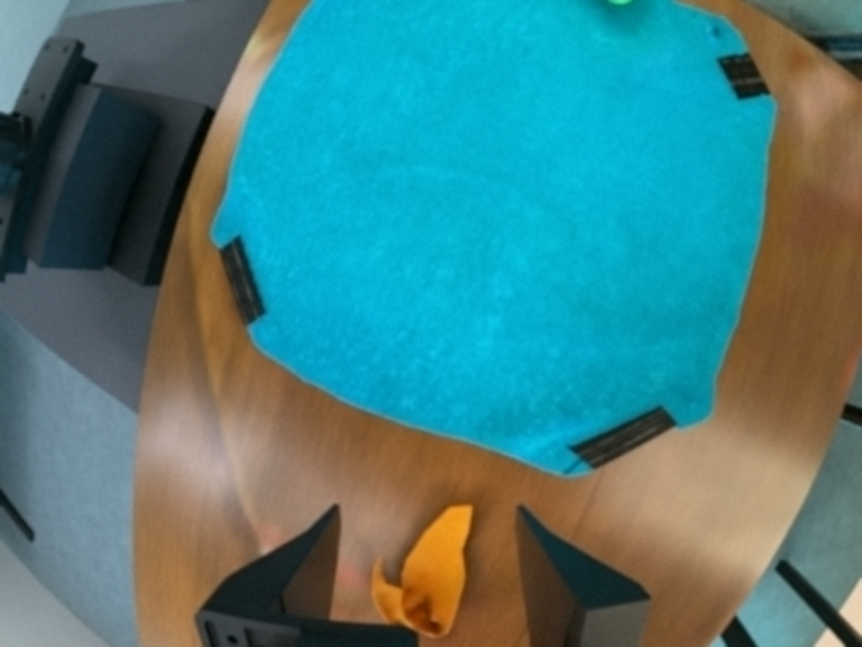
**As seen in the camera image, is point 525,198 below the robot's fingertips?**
No.

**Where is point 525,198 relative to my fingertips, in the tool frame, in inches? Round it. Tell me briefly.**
Go 2 inches right, 6 inches up and 2 inches forward.

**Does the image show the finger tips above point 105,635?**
Yes.

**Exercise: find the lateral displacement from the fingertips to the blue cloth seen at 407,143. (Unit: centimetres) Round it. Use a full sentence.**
The left/right gap between the gripper fingers and the blue cloth seen at 407,143 measures 1 centimetre left.

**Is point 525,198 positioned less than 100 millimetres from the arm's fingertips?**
no

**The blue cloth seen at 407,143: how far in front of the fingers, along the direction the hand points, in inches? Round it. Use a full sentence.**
The forward distance from the fingertips along the approach axis to the blue cloth seen at 407,143 is 2 inches.

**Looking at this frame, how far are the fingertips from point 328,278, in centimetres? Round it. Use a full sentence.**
The straight-line distance between the gripper tips and point 328,278 is 14 centimetres.

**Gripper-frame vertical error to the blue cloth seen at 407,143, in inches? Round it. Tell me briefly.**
Go 7 inches up.

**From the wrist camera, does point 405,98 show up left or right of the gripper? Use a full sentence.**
In the photo, point 405,98 is found to the left of the gripper.

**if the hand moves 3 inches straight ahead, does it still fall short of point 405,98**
no

